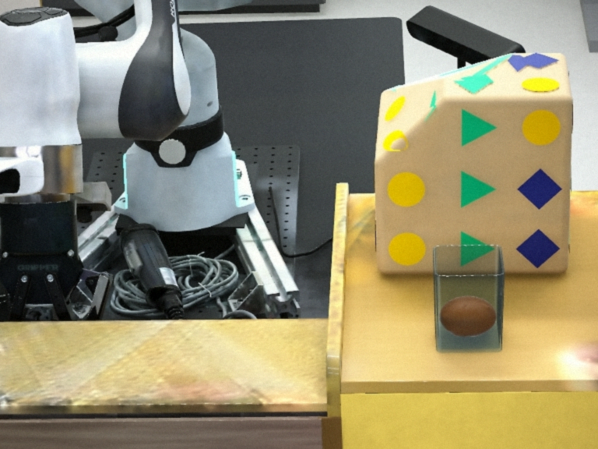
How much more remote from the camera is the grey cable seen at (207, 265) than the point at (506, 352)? Approximately 0.79 m
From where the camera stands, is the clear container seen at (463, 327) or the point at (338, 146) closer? The clear container seen at (463, 327)
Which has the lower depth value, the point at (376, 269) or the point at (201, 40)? The point at (376, 269)
